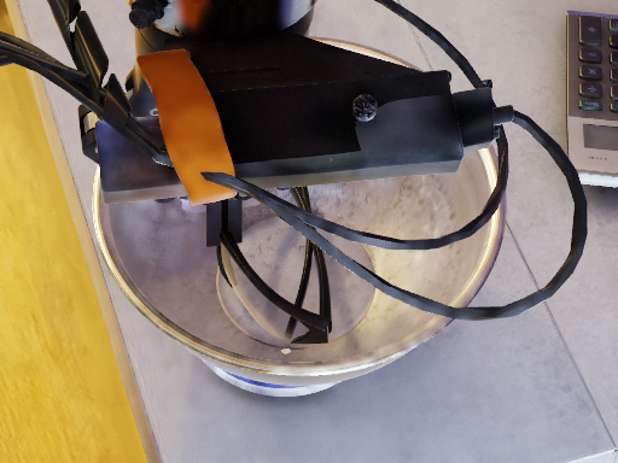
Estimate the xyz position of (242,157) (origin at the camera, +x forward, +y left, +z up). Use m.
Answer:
(0.665, 0.025, 0.028)

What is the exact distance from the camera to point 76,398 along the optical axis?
176.7cm

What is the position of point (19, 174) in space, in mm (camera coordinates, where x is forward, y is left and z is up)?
(1929, 318, 63)

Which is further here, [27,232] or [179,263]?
[27,232]

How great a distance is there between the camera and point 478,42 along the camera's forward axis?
3.464 ft

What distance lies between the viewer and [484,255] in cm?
83.2

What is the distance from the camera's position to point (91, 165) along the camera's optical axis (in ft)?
3.247

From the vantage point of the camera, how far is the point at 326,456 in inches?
34.95

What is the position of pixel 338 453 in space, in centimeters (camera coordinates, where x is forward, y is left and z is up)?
(88.9, -1.5, -11.3)

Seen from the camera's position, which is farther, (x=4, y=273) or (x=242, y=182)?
(x=4, y=273)

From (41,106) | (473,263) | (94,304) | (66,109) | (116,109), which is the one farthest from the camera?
(94,304)

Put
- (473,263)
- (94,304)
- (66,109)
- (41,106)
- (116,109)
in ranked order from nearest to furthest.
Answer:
(116,109), (473,263), (66,109), (41,106), (94,304)

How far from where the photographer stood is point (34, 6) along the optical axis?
1.058 metres

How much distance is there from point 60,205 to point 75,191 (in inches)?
36.45

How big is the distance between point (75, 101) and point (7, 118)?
3.215ft

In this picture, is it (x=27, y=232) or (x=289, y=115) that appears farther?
(x=27, y=232)

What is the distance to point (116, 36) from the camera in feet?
3.435

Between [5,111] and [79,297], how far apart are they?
0.881 ft

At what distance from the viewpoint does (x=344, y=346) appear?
2.903 ft

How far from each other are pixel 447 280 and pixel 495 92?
19.2 cm

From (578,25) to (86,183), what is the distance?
310 millimetres

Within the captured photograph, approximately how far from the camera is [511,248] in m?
0.968

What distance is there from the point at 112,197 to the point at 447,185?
27.6 centimetres
